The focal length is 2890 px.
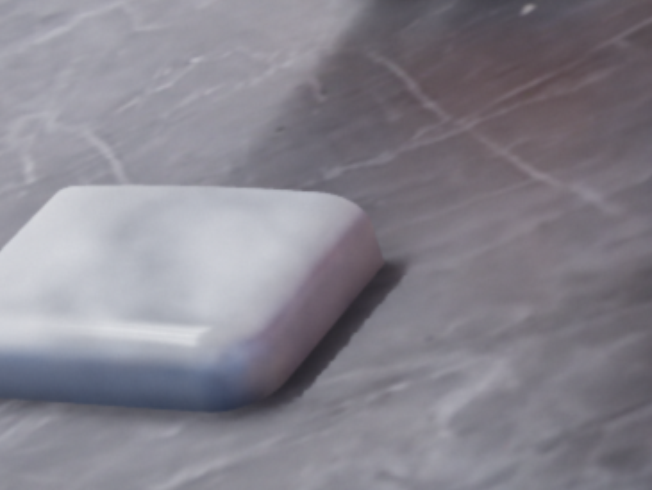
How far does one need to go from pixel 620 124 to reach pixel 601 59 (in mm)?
21

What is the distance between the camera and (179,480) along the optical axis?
0.348 m

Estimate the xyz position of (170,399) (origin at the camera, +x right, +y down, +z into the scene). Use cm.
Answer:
(-1.9, 1.9, 36.2)

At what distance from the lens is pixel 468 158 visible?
0.400 m

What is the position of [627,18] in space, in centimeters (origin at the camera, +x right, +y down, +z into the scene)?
(4.4, -3.3, 42.4)

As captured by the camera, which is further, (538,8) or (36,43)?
(36,43)

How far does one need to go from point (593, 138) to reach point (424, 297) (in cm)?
4.0

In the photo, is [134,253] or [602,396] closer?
[602,396]

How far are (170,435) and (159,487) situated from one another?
0.011m

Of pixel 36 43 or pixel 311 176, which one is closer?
pixel 311 176

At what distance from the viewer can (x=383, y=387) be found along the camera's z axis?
0.354m

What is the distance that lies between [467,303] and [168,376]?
0.039 m

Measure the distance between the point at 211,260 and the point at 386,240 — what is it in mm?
27

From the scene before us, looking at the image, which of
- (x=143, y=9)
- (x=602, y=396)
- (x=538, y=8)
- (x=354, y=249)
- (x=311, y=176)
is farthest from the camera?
(x=143, y=9)

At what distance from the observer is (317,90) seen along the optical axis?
1.418 feet

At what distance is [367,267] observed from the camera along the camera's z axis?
14.83 inches

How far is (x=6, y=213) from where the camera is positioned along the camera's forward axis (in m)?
0.425

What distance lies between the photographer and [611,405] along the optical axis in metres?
0.336

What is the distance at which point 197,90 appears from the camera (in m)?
0.444

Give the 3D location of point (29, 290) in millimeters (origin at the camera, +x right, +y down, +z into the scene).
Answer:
(-39, 6, 377)

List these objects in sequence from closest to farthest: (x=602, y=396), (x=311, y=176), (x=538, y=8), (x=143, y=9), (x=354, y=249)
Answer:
(x=602, y=396), (x=354, y=249), (x=311, y=176), (x=538, y=8), (x=143, y=9)

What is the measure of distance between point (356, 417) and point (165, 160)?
88mm

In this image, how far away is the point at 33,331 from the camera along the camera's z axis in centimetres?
37.0
